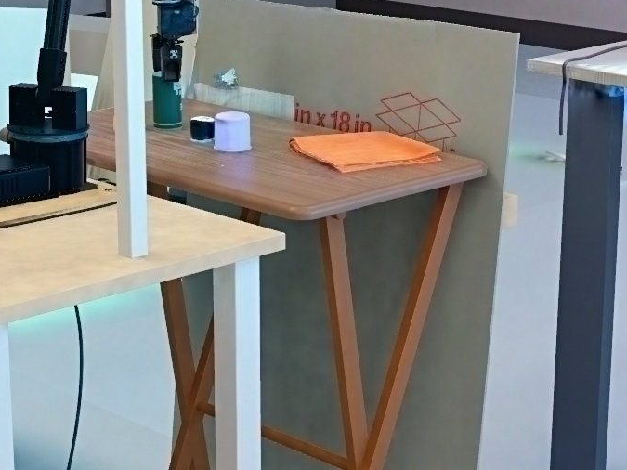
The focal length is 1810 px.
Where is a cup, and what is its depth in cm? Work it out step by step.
Position in the image: (232, 126)
Edge pixels: (232, 111), (232, 152)
Size in the image = 152 − 111 = 41 px
Real size ≈ 5.6 cm
Distance from the camera = focal length × real size ÷ size in the image = 1810 × 5.6 ÷ 41 = 247.2 cm
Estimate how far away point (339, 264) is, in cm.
221.0
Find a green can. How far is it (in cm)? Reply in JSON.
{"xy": [170, 121], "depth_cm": 249.4}
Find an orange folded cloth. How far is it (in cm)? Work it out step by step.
Position in the image: (376, 144)
Edge pixels: (306, 155), (432, 146)
Size in the image = √((432 − 306)² + (155 − 146)²) = 126 px
Real size ≈ 16.1 cm
Distance from the camera = focal length × real size ÷ size in the image = 1810 × 16.1 ÷ 126 = 231.3 cm
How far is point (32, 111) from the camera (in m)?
2.165
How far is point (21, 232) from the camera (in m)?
2.035
